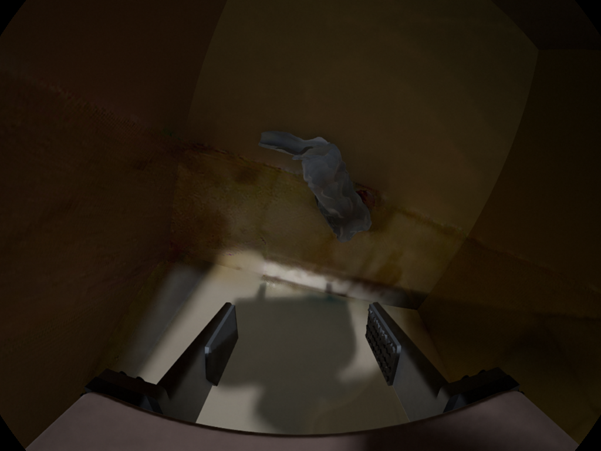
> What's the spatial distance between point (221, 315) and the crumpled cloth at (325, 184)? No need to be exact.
About 16cm
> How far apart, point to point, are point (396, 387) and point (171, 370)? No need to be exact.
About 10cm
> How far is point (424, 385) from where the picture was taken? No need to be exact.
About 7cm
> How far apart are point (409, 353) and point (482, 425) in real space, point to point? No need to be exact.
About 5cm
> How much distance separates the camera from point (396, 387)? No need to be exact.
About 9cm
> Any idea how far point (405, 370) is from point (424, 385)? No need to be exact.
About 2cm
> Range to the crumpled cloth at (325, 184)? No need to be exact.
About 23cm
